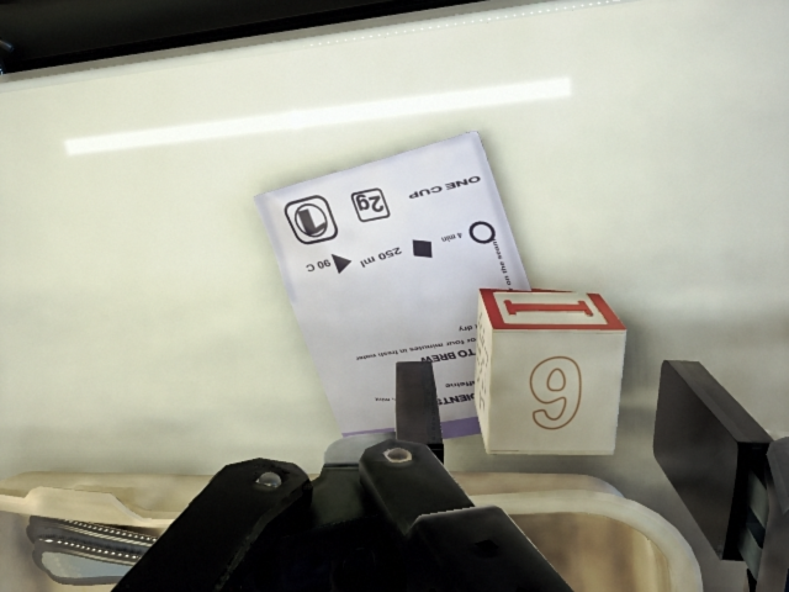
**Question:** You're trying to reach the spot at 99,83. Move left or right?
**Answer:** Left!

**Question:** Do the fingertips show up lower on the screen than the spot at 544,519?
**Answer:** Nope.

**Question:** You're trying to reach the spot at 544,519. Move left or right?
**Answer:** Right!

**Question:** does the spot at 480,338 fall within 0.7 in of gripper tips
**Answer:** nope

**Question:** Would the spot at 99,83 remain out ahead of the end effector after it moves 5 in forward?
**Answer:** nope

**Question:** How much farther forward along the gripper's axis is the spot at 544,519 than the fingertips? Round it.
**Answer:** That'd be 2 in.

